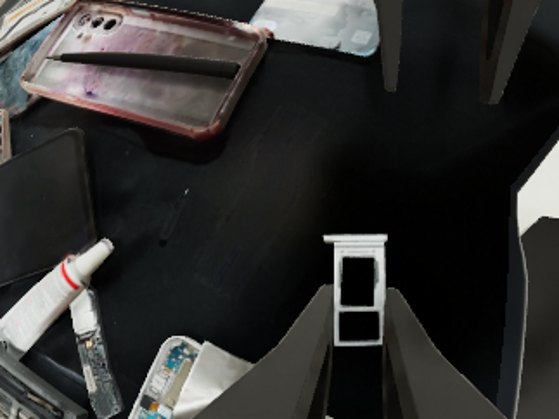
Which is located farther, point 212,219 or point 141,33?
point 141,33

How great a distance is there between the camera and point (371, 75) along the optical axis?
210 millimetres

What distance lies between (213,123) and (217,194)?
3.7 centimetres

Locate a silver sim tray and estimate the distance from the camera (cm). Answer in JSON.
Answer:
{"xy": [367, 243], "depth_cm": 11.4}

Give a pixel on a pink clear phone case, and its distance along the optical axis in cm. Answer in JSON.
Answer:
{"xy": [149, 104], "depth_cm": 22.8}

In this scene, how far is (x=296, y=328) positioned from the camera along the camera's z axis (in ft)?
0.26

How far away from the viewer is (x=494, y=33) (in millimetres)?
114

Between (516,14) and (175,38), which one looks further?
(175,38)

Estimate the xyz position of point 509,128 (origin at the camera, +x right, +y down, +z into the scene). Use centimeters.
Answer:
(12.5, -4.8, 19.1)

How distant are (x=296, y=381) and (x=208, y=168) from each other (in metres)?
0.17

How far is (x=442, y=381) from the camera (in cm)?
5.7

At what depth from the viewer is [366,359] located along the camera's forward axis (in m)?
0.17

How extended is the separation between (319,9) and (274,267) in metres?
0.16

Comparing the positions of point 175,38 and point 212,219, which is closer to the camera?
point 212,219

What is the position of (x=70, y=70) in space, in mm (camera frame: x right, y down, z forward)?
(-150, -98, 243)

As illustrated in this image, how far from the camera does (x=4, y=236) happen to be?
21.0 centimetres

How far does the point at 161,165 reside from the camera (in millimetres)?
219

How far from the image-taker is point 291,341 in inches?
2.90

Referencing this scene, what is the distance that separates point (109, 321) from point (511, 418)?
0.21 meters
